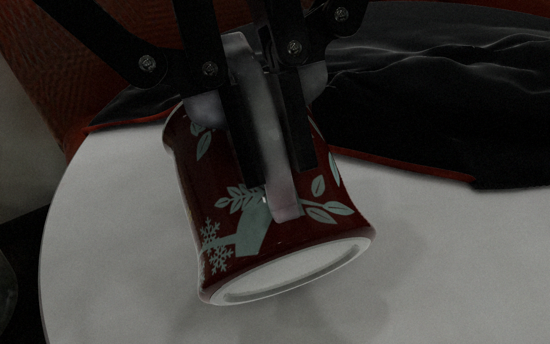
(1) Let me know the depth of point (464,104).
1: 1.162 metres 2: 0.297 metres 3: 0.150 metres 4: 0.588 metres
Solution: 2
(2) What is the depth value of point (266,339)?
1: 0.495 metres 2: 0.227 metres
Solution: 2
(3) What depth would a depth sensor at the camera report for point (420,114)?
1: 0.606 metres 2: 0.316 metres 3: 0.165 metres
Solution: 2
(4) What distance is point (138,201) from the camera at?
1: 0.772 metres 2: 0.502 metres 3: 0.212 metres 4: 0.326 metres
Solution: 4
(5) How far from the camera would you say point (343,103) is?
1: 0.641 metres 2: 0.177 metres 3: 1.220 metres 4: 0.337 metres
Solution: 4
(6) Can you tell me whether point (30,91) or point (444,183) is closer to the camera?
1: point (444,183) 2: point (30,91)
Solution: 1
(7) How far from point (266,339) is point (138,201)?
1: 0.092 metres 2: 0.027 metres 3: 0.170 metres 4: 0.050 metres
Solution: 3
